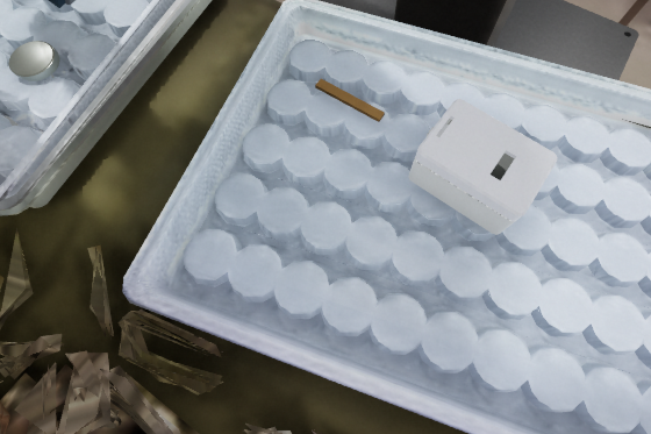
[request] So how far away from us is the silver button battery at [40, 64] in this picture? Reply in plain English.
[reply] Roughly 9.5 cm.
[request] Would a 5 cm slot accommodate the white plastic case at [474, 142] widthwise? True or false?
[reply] true
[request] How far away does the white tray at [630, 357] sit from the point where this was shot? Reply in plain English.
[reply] 8.4 cm, roughly.
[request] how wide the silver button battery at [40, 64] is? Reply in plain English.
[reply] I'd put it at 1.1 cm.
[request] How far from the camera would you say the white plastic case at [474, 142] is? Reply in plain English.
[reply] I'd estimate 8.3 cm.
